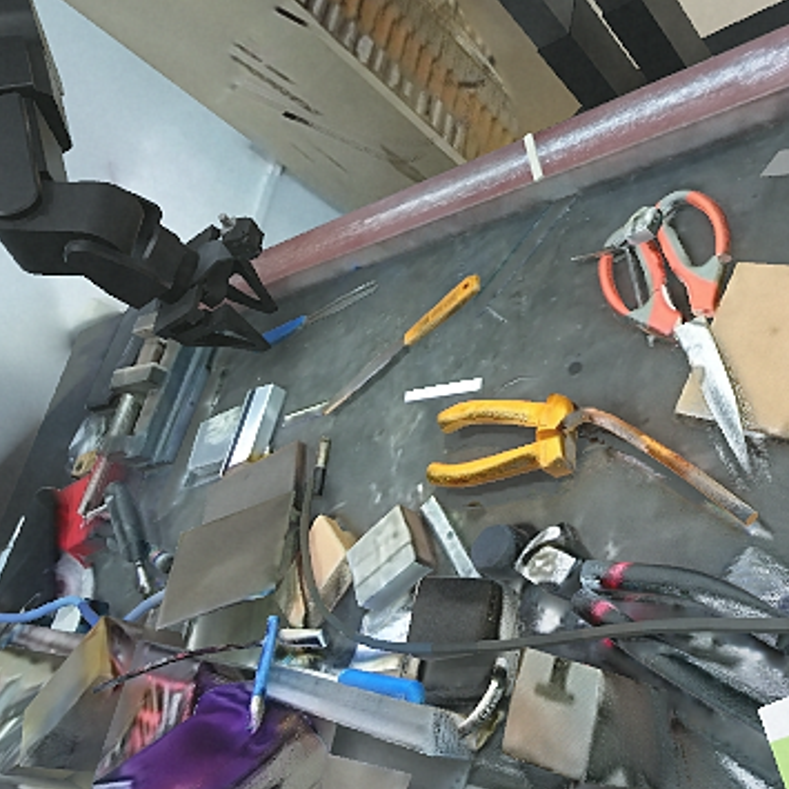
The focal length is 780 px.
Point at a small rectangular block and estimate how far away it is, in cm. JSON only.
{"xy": [590, 747], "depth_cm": 34.1}
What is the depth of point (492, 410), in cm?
52.9
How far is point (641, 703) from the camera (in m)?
0.376
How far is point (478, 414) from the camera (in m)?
0.538
